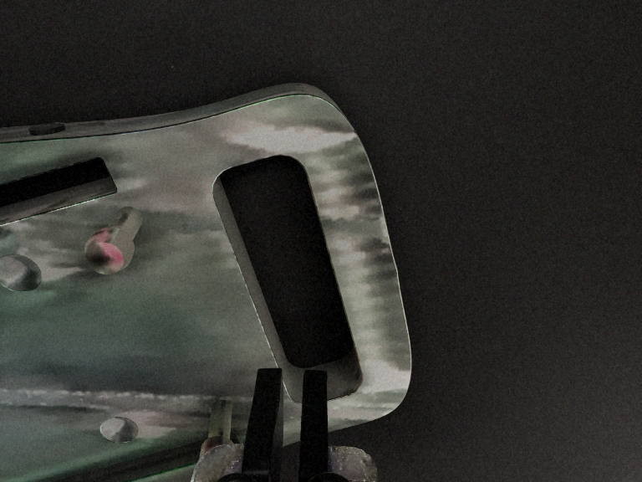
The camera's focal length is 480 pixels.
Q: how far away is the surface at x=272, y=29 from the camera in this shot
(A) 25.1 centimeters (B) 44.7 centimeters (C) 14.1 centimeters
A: C
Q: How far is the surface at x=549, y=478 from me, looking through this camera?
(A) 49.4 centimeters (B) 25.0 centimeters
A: B
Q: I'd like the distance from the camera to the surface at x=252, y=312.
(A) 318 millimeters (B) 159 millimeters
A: B
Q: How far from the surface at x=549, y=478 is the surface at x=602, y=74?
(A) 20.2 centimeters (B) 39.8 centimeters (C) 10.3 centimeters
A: A
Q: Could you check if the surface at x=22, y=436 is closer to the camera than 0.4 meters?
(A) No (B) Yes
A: B
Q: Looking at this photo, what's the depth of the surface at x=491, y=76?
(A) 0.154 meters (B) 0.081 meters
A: A
